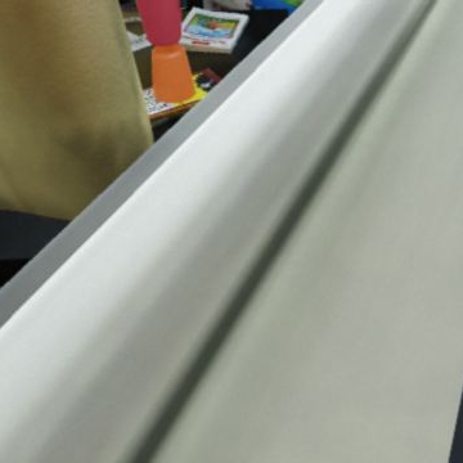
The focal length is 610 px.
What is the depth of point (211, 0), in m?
1.894
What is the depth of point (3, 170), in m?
0.413
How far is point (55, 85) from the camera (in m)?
0.353
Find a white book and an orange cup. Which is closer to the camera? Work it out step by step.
White book: at (199, 22), depth ≈ 138.0 cm
Orange cup: at (172, 64), depth ≈ 102.7 cm
Compare the depths: 102.7 < 138.0
Closer: orange cup
